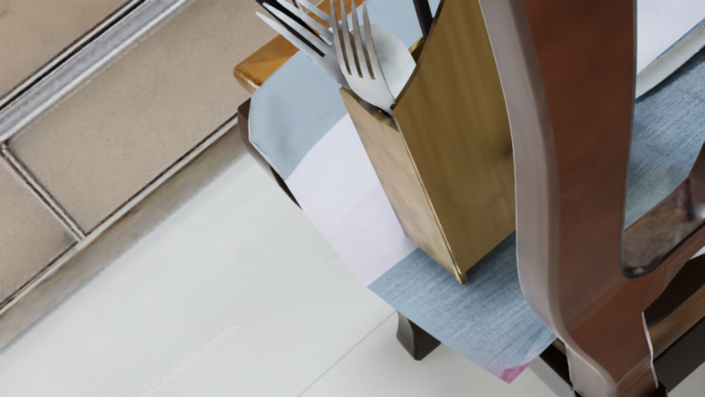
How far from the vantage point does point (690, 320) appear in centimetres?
56.3

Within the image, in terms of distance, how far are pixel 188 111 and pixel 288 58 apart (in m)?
0.518

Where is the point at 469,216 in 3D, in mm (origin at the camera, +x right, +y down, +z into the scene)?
(67, 10, 563)

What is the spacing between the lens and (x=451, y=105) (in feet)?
1.660

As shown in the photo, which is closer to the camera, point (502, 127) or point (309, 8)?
point (309, 8)

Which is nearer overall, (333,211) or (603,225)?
(603,225)

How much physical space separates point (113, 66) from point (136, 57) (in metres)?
0.030

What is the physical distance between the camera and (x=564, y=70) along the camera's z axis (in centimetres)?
30.7

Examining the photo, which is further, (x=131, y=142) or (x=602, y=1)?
(x=131, y=142)

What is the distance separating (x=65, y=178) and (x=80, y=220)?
0.070 m

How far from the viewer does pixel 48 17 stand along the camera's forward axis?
110.9 centimetres

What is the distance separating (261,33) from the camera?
1.290 metres

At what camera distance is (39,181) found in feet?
3.963

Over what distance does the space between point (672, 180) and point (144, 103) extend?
79.1 cm

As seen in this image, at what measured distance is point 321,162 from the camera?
2.308ft

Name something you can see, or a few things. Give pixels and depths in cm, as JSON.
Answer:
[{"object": "metal fork", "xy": [379, 91], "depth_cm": 47.6}]

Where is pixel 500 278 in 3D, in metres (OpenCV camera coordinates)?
(0.090, 0.048, 0.597)

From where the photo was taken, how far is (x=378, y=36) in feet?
1.761
